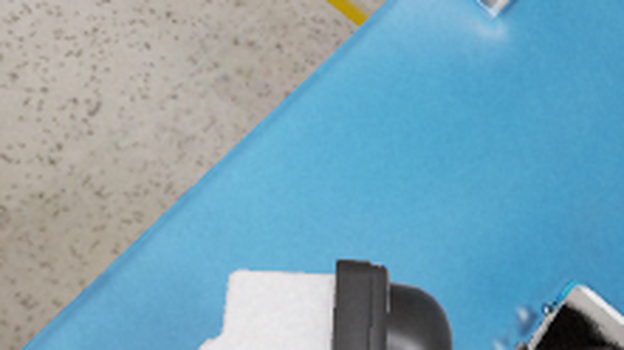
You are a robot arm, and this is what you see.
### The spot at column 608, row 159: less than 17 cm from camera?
No

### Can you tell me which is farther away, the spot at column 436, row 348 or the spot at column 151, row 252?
spot at column 151, row 252

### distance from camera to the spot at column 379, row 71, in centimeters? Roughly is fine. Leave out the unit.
27

